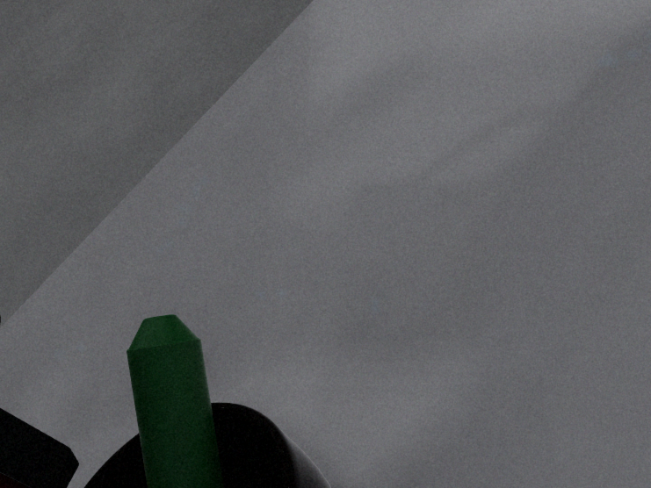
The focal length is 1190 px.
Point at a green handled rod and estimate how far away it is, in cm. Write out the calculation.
Pixel: (166, 419)
Endpoints: (144, 464), (218, 452)
Size in the image = √((218 − 144)² + (464 − 452)²) = 75 px
Physical size ≈ 1.2 cm
Distance from the camera = focal length × physical size / size in the image = 1190 × 1.2 / 75 = 19.0 cm
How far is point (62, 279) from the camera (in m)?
0.305
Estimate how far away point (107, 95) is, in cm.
211.3
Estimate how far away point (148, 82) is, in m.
2.054
